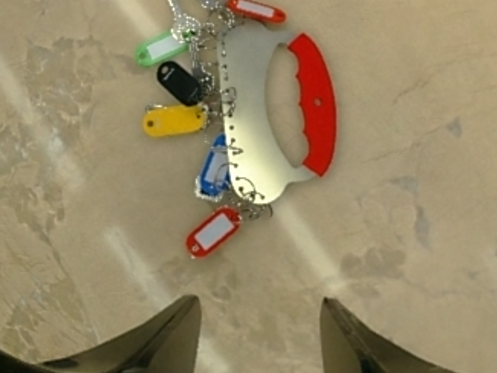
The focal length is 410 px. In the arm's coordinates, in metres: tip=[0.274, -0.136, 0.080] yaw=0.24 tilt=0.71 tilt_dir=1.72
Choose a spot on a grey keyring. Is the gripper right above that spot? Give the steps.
Grey keyring: at (253, 155)
Where the gripper would land: (245, 232)
Error right in the image ≈ 0.005 m
Error up in the image ≈ 0.061 m
Image right, in the arm's axes = (cos(yaw), sin(yaw)) = (cos(0.24), sin(0.24)) = (0.971, 0.238)
Image up, in the arm's axes = (-sin(yaw), cos(yaw)) = (-0.238, 0.971)
Move = error right · image right + error up · image up = 0.005 · (0.971, 0.238) + 0.061 · (-0.238, 0.971) = (-0.010, 0.060) m
Target = tip + move = (0.274, -0.136) + (-0.010, 0.060) = (0.264, -0.076) m
Length of the move = √((-0.010)² + 0.060²) = 0.061 m
Lined up (within 0.02 m)? 0.061 ≥ 0.02, so no
